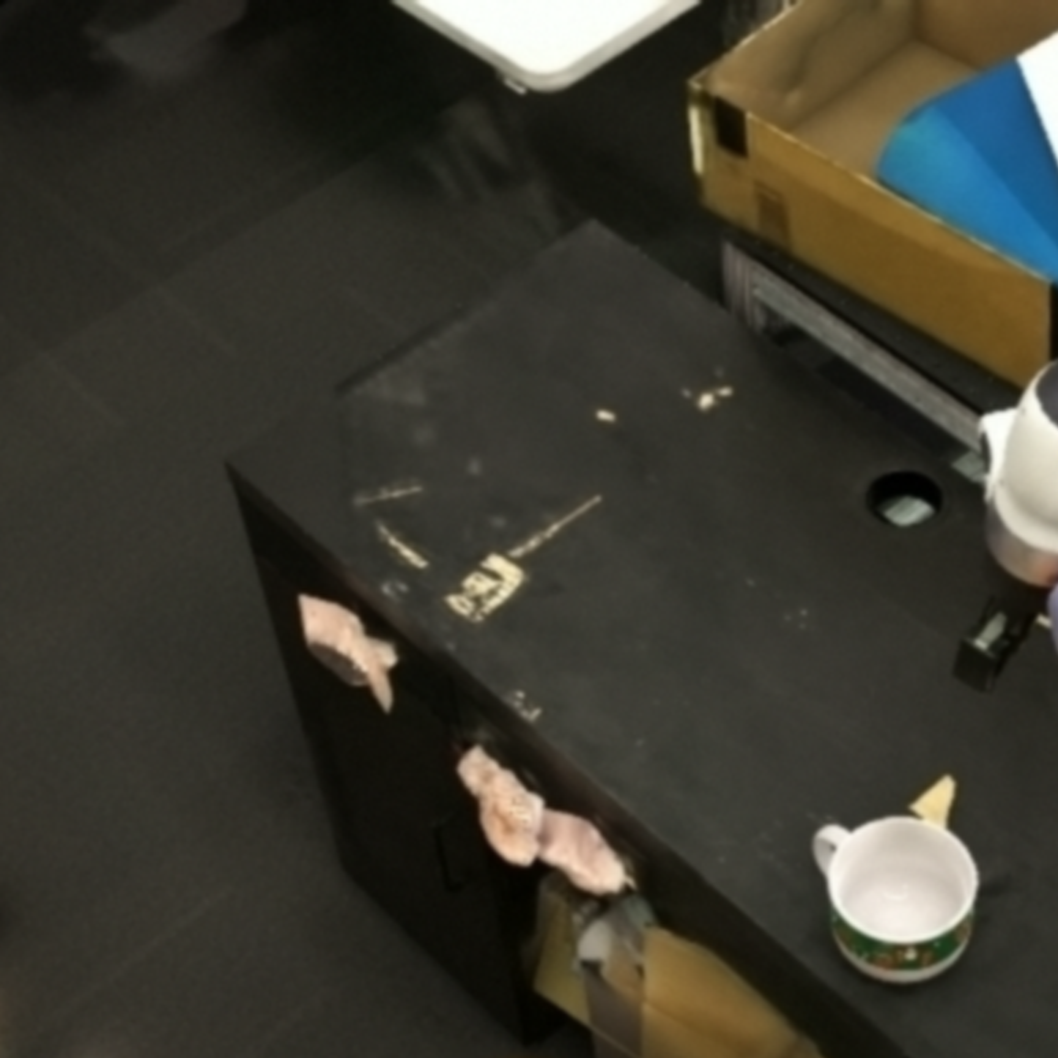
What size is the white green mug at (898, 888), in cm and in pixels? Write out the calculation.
Actual size: about 13.3 cm
Opposite edges: (889, 816), (910, 980)
Size in pixels = sqrt((910 - 889)^2 + (980 - 816)^2) = 165 px
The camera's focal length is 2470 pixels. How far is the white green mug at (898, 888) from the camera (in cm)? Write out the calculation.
Depth = focal length * actual size / size in pixels = 2470 * 13.3 / 165 = 199.1 cm
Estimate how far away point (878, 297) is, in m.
2.41
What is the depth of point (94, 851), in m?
3.08
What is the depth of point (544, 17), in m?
2.92
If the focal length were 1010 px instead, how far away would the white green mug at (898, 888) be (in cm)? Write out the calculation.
Depth = focal length * actual size / size in pixels = 1010 * 13.3 / 165 = 81.4 cm
